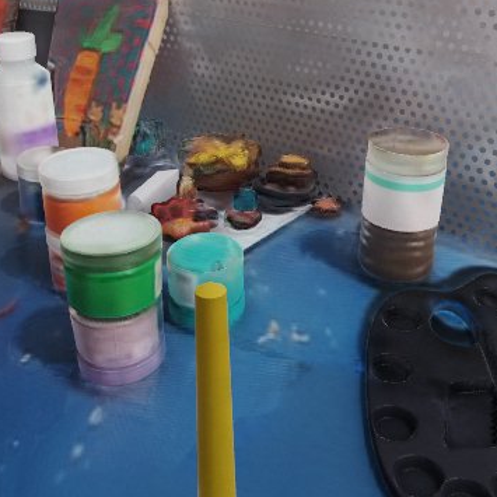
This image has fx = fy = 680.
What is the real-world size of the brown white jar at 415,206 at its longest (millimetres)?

Measured end to end, the brown white jar at 415,206 is approximately 130 millimeters.

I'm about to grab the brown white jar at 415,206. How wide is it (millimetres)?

The width across the brown white jar at 415,206 works out to 62 millimeters.

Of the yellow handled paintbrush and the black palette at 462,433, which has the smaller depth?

Of the yellow handled paintbrush and the black palette at 462,433, nearest the camera position is the yellow handled paintbrush.

